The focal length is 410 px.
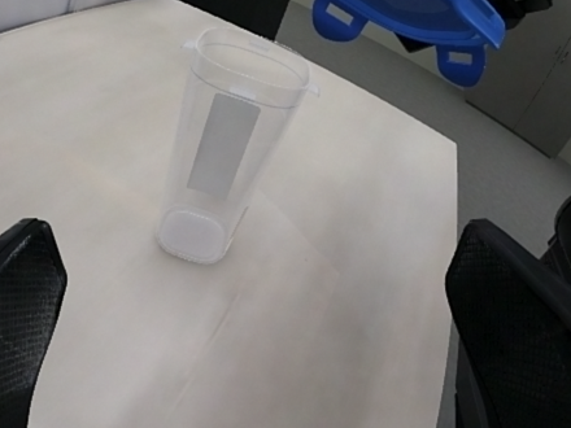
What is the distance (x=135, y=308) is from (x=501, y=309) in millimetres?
252

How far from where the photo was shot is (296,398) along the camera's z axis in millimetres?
273

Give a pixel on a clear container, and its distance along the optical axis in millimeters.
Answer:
(230, 118), 227 millimeters

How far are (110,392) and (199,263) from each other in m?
0.13

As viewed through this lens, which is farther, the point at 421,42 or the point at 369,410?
the point at 369,410

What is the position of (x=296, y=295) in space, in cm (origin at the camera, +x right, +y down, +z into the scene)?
(1.0, 6.8, 34.1)

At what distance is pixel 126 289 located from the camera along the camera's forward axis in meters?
0.28

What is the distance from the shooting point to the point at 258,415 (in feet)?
0.83

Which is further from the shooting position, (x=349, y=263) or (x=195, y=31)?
(x=195, y=31)

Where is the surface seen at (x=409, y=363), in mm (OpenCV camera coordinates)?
(108, 130, 330)

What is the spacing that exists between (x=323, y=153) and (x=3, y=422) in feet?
1.59

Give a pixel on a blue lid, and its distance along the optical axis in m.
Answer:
(447, 3), 0.146 m

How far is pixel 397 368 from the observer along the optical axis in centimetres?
32.2

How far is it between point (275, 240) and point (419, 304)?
15.7 cm

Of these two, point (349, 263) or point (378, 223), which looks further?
point (378, 223)

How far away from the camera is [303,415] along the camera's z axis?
26.5 centimetres

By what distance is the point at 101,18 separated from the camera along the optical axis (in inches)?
22.88

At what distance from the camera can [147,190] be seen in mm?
358

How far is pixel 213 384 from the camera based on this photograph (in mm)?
258
